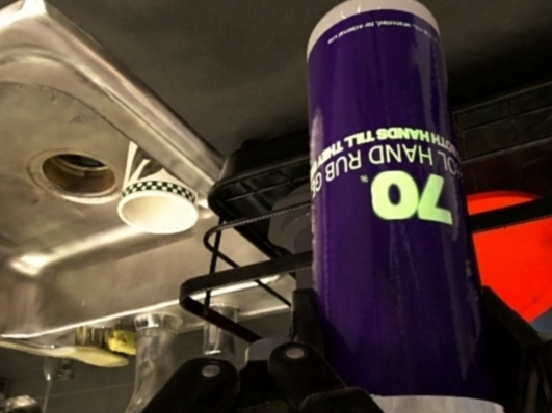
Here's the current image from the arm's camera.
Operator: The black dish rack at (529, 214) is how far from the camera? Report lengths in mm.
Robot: Approximately 241 mm.
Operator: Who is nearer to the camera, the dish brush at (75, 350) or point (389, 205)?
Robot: Point (389, 205).
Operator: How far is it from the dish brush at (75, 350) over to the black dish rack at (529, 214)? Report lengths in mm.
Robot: Approximately 638 mm.
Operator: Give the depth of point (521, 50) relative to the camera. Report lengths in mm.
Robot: Approximately 325 mm.
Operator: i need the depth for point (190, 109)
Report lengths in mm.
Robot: Approximately 360 mm.
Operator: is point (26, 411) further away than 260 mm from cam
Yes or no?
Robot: Yes.
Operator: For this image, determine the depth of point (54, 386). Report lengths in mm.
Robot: Approximately 930 mm.
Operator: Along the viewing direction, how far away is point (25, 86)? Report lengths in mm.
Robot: Approximately 511 mm.
